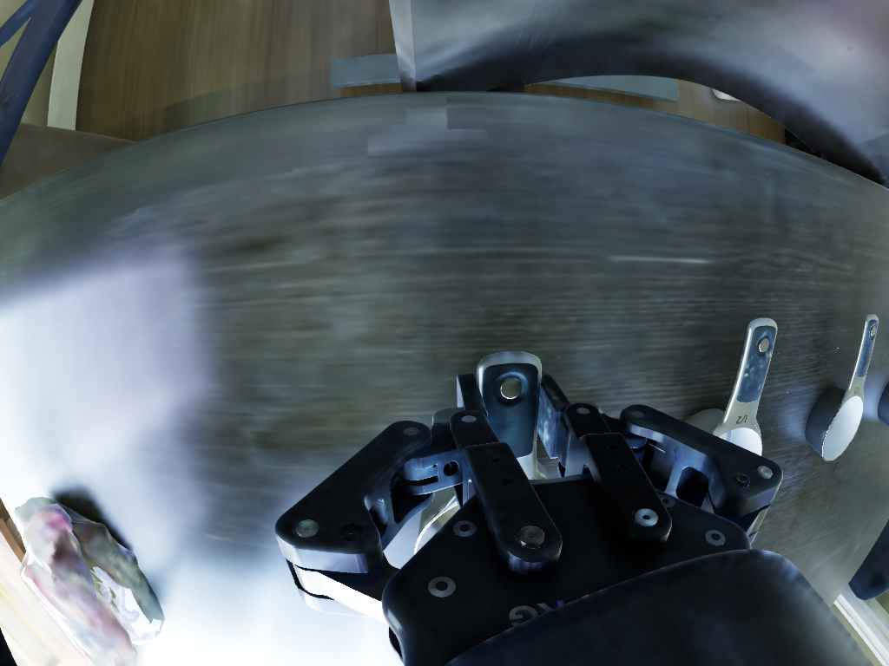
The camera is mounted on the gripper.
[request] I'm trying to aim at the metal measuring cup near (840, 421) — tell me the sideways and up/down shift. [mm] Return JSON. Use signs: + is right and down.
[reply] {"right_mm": 347, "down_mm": 73}
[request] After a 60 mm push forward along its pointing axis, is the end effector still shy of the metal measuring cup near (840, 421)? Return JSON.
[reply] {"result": false}
